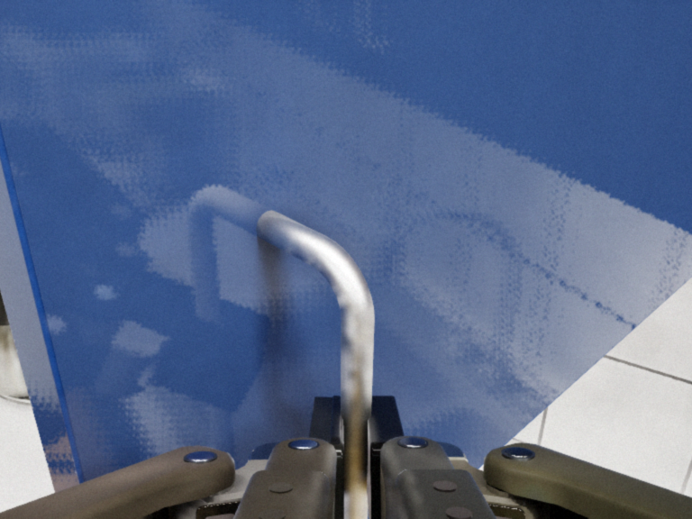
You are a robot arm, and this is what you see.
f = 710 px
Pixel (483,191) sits 21.8 cm from the camera.
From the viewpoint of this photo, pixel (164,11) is 12.0 cm away.
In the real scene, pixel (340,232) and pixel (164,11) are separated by 7.2 cm, point to point.
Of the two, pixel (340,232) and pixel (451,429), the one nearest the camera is pixel (340,232).
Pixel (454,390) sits 25.4 cm from the camera.
